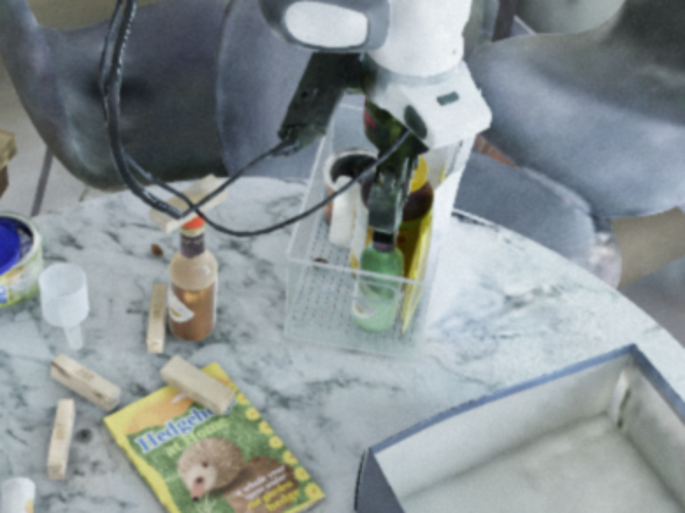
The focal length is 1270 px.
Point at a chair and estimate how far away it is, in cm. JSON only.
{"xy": [620, 115], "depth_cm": 217.0}
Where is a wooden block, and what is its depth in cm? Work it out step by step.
Position in the image: (218, 404)
Endpoints: (165, 365), (229, 405)
Apparent span = sqrt((229 - 165)^2 + (405 - 365)^2) = 75 px
Physical span: about 7.9 cm
Depth = focal length * physical span / apparent span = 1270 * 7.9 / 75 = 133.8 cm
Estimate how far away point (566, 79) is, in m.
2.211
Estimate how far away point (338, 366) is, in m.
1.337
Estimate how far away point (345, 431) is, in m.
1.280
